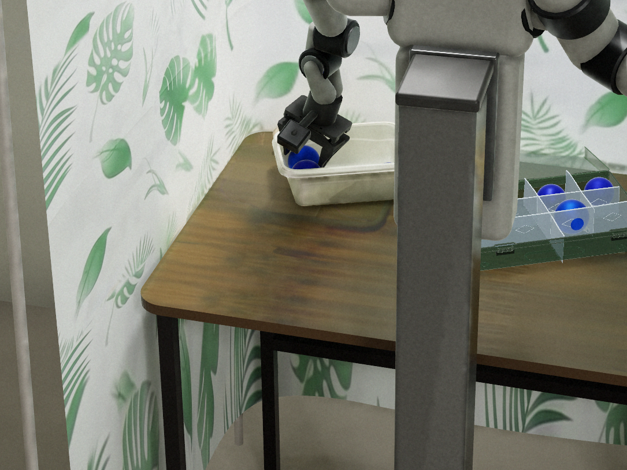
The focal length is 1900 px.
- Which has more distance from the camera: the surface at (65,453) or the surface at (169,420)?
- the surface at (65,453)
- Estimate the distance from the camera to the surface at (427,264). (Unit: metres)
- about 2.56 m
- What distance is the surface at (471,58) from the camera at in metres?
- about 2.52 m
